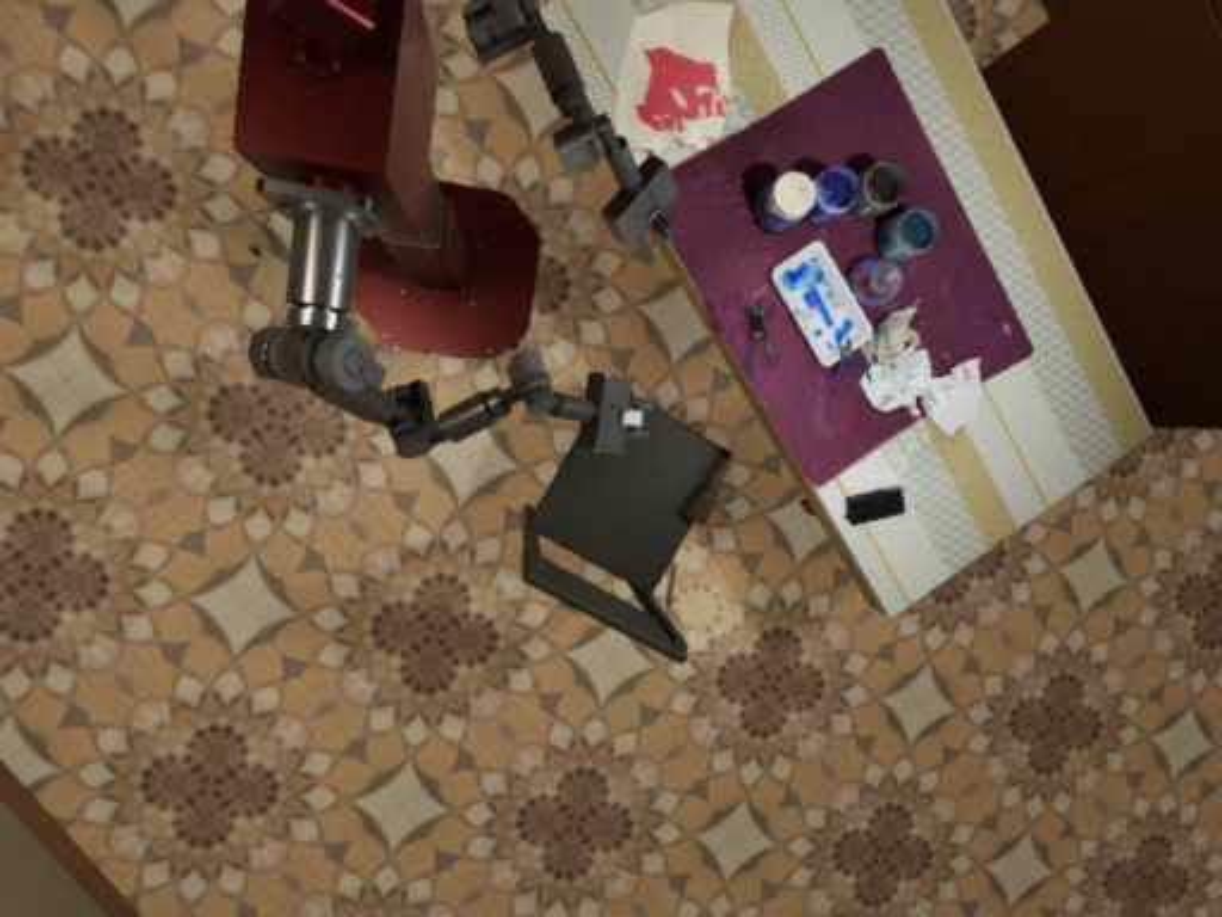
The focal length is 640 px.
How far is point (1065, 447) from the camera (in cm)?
174.8
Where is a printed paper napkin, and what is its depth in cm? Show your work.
Location: (948, 409)
Edge pixels: (936, 377), (956, 429)
Size in pixels = sqrt((956 - 936)**2 + (429 - 377)**2) = 56 px
Physical size ~ 14.4 cm
Depth = focal length * physical size / size in pixels = 640 * 14.4 / 56 = 164.6 cm
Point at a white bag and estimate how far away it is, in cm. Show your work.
Location: (652, 84)
Edge pixels: (618, 76), (729, 80)
Size in pixels = sqrt((729 - 618)**2 + (80 - 76)**2) = 111 px
Physical size ~ 25.7 cm
Depth = focal length * physical size / size in pixels = 640 * 25.7 / 111 = 148.2 cm
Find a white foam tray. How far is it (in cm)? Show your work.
Location: (858, 337)
Edge pixels: (794, 255), (846, 346)
Size in pixels = sqrt((846 - 794)**2 + (346 - 255)**2) = 105 px
Physical size ~ 26.3 cm
Depth = focal length * physical size / size in pixels = 640 * 26.3 / 105 = 160.3 cm
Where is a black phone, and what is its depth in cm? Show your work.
Location: (889, 507)
Edge pixels: (847, 511), (904, 498)
Size in pixels = sqrt((904 - 847)**2 + (511 - 498)**2) = 58 px
Physical size ~ 16.0 cm
Depth = focal length * physical size / size in pixels = 640 * 16.0 / 58 = 176.6 cm
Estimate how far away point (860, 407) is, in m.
1.650
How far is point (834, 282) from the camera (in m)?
1.602
